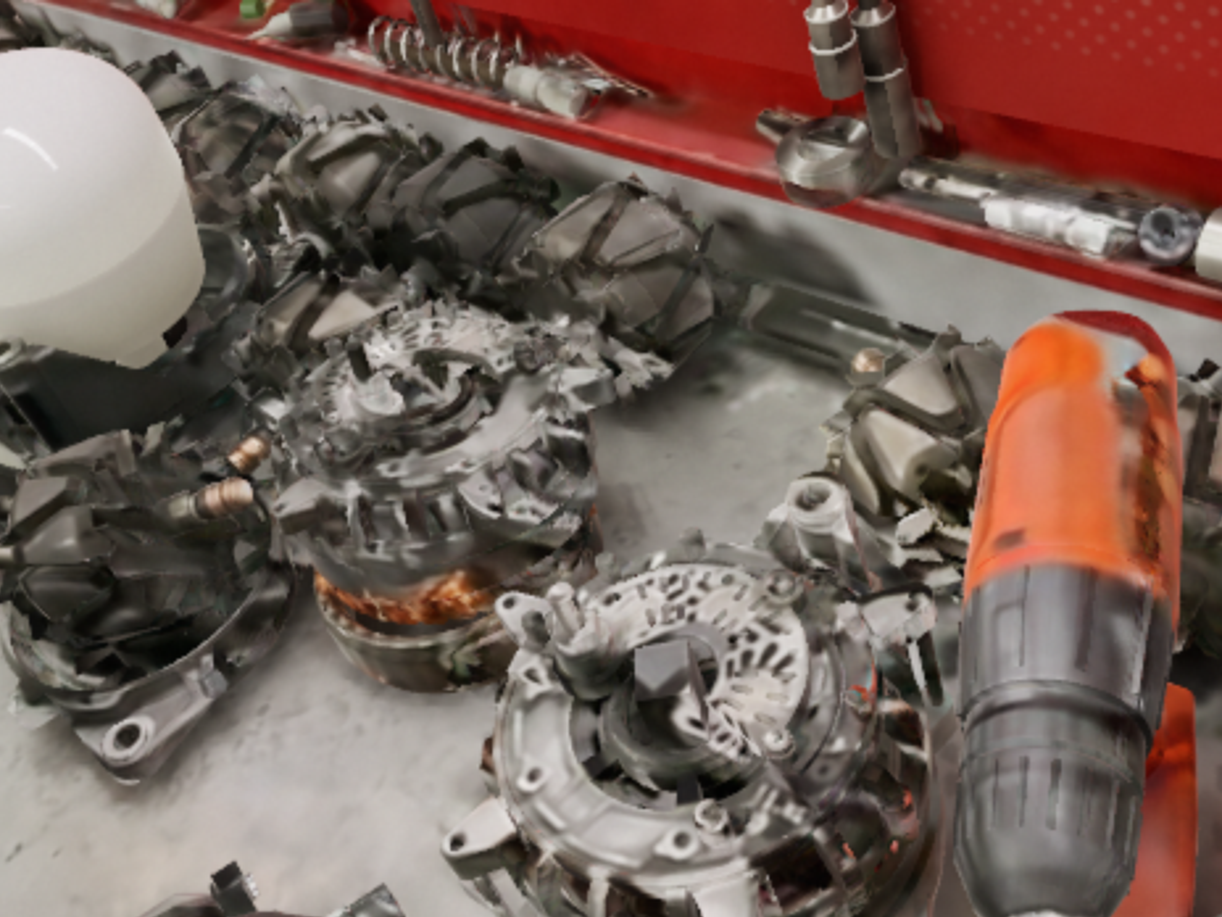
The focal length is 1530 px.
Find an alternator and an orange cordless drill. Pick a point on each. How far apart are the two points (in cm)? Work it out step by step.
Alternator: at (430, 386), depth ≈ 62.9 cm
Orange cordless drill: at (1046, 720), depth ≈ 30.3 cm
Difference across the image ≈ 19.0 cm
Depth difference = 62.9 - 30.3 = 32.6 cm
Straight-line distance = sqrt(difference across the image^2 + depth difference^2) = sqrt(19.0^2 + 32.6^2) = 37.7 cm
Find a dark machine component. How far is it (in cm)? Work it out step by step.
Pixel: (138, 515)
Opposite edges: (2, 573), (252, 490)
Size in the image = sqrt((252 - 2)^2 + (573 - 490)^2) = 263 px
Physical size ≈ 11.1 cm
Depth = focal length * physical size / size in the image = 1530 * 11.1 / 263 = 64.6 cm
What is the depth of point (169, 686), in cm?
63.0
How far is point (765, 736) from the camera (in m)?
0.400
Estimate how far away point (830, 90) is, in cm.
53.3
